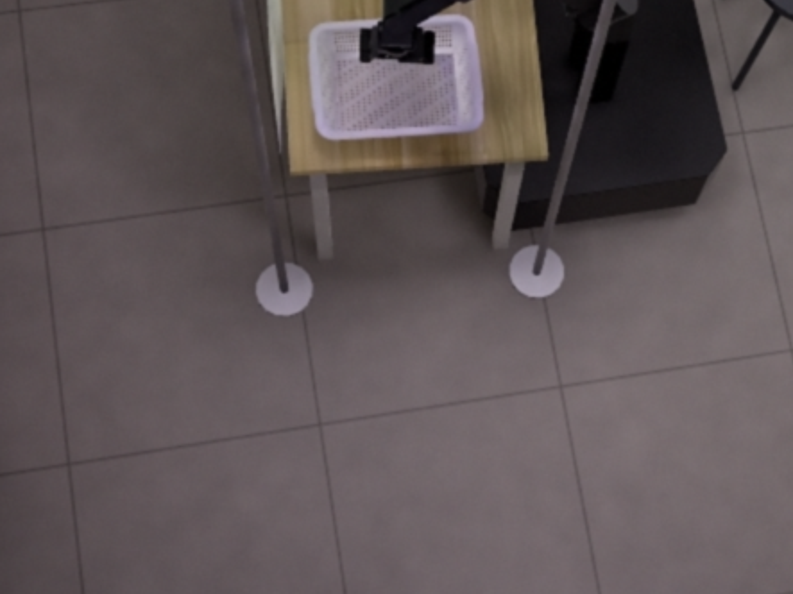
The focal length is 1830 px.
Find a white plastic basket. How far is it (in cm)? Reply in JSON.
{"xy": [319, 36], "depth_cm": 388.7}
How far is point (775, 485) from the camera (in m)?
4.551
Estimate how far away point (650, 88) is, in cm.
456.6
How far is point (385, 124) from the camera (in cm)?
393.4
